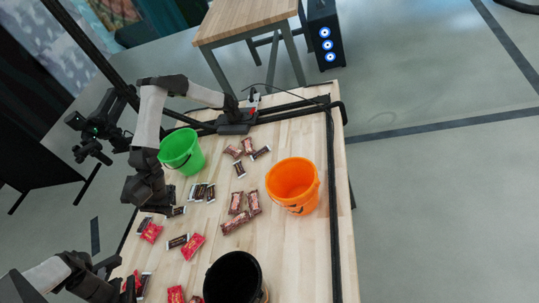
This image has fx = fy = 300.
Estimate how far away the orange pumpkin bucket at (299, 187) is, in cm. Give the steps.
True size: about 17.2 cm
Edges: (285, 158), (301, 215)
Size in the image = sqrt((301 - 285)^2 + (215 - 158)^2) = 59 px
Depth = focal length * true size / size in the image = 300 * 17.2 / 59 = 87.5 cm
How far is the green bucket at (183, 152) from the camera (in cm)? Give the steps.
True size: about 18.2 cm
Edges: (172, 132), (187, 176)
Size in the image = sqrt((187 - 172)^2 + (176 - 132)^2) = 46 px
Depth = focal length * true size / size in the image = 300 * 18.2 / 46 = 118.7 cm
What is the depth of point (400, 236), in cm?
160.7
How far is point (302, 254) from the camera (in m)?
0.80
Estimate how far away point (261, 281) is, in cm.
66.8
